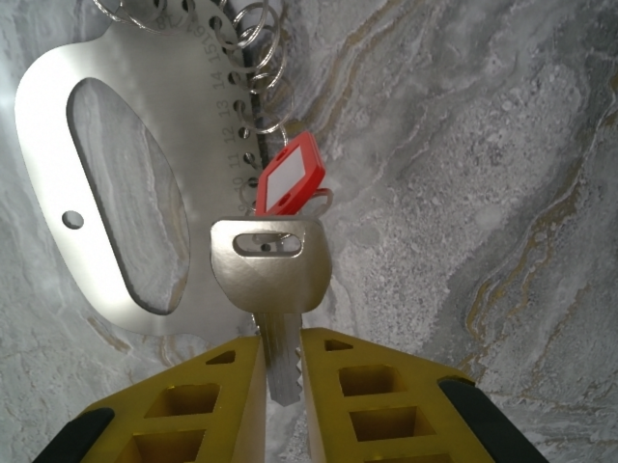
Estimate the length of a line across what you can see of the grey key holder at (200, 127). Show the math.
Actual size ≈ 13.1 cm
Opposite edges: (154, 5), (154, 336)
Apparent size = 336 - 5 = 331 px
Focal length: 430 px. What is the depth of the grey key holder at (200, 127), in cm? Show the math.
Distance from the camera = focal length · actual size / apparent size = 430 · 13.1 / 331 = 17.0 cm
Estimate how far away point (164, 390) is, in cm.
7.2
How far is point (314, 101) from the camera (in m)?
0.161
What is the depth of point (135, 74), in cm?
14.7
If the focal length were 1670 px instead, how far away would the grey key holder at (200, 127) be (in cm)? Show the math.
Distance from the camera = focal length · actual size / apparent size = 1670 · 13.1 / 331 = 66.1 cm
